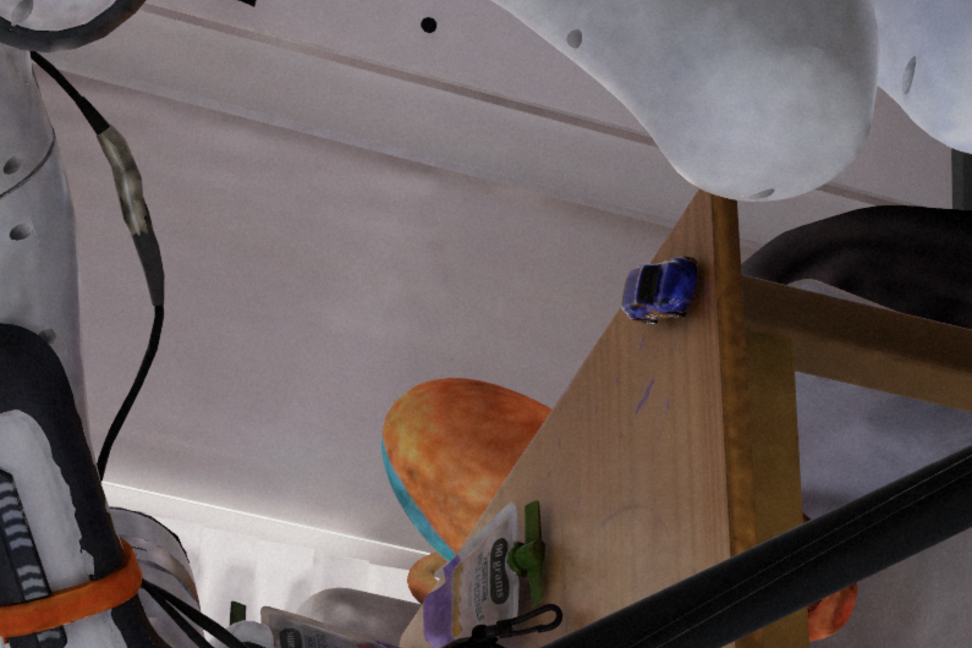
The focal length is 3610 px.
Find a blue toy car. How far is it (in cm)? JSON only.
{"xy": [659, 292], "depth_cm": 199.5}
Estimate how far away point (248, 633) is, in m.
1.817
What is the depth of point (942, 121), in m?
1.665
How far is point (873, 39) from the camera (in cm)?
157.8
